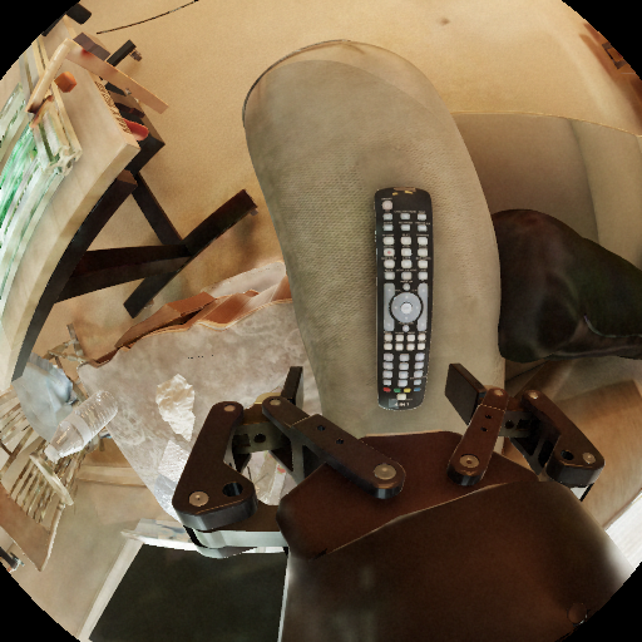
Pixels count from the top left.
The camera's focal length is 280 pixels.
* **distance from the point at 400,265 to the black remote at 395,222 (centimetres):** 3.5
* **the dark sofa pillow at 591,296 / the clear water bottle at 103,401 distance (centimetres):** 77.8
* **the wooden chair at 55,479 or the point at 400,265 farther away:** wooden chair at 55,479
